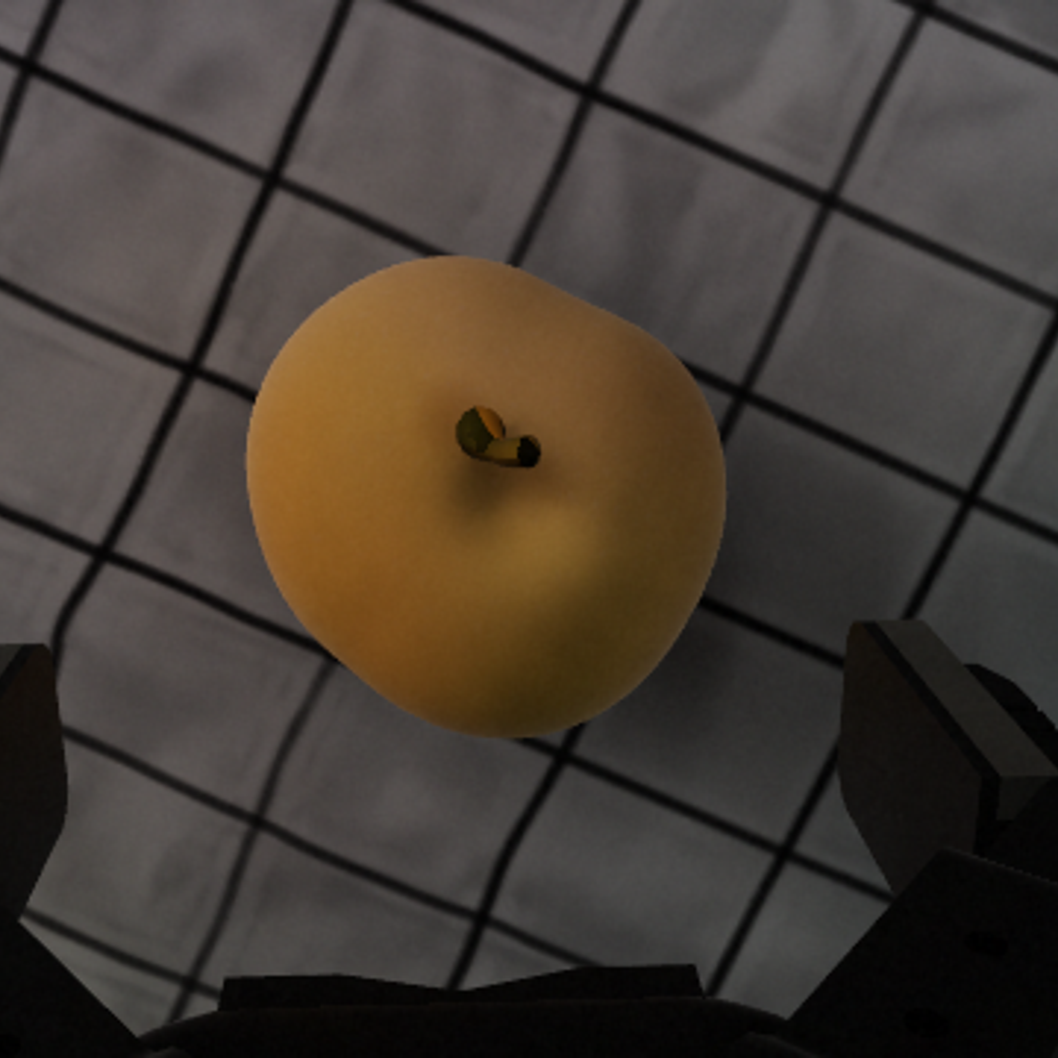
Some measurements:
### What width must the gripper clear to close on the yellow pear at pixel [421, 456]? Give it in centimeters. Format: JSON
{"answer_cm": 7.3}

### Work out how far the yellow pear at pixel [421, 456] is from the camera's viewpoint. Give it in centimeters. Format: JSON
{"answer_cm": 18.7}

